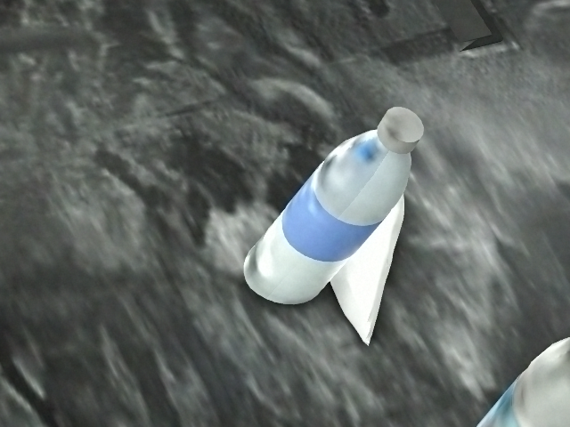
| lens-to-surface at (520, 400) distance (meters) | 1.45 |
| the small water bottle seen at (336, 198) camera distance (meters) | 1.53 |
| sensor-to-surface at (309, 284) distance (meters) | 1.62 |
| depth at the surface at (388, 268) (meters) | 1.67 |
| the surface at (318, 206) depth (from camera) (meters) | 1.55 |
| the surface at (310, 211) z distance from camera (meters) | 1.55 |
